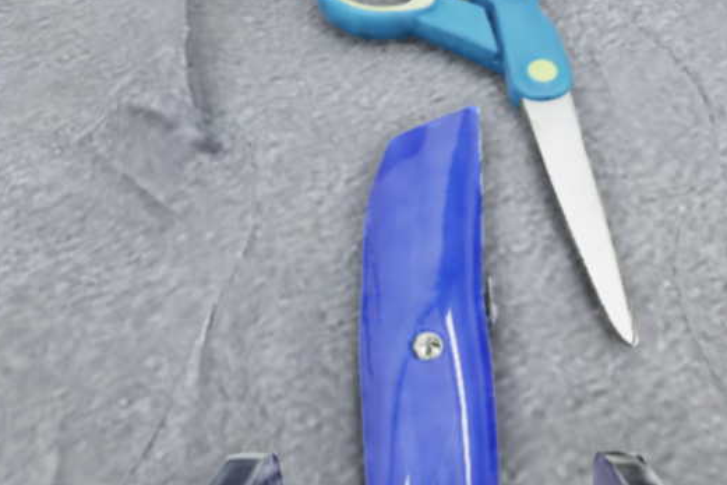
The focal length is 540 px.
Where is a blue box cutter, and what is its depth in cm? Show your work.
Location: (451, 424)
Edge pixels: (360, 362), (492, 362)
Size in pixels = 492 - 360 = 132 px
Physical size ≈ 3.4 cm
Distance = focal length · physical size / size in pixels = 540 · 3.4 / 132 = 13.9 cm
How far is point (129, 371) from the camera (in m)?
0.15
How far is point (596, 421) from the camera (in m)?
0.14
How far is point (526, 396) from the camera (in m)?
0.14
